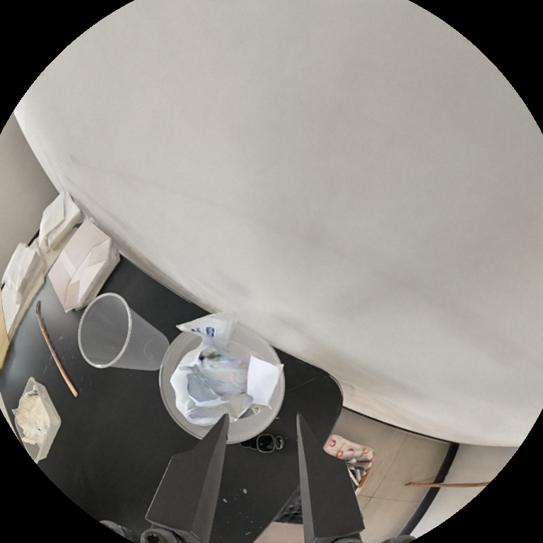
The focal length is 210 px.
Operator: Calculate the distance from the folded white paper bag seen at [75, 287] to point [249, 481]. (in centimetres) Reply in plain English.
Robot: Just about 43.6 centimeters.
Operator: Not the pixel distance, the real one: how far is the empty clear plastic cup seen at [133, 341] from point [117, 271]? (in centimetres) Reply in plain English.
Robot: About 23.4 centimeters, straight-line.
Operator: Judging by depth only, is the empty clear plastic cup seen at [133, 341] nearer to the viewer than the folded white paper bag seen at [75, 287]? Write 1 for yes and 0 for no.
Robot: 1
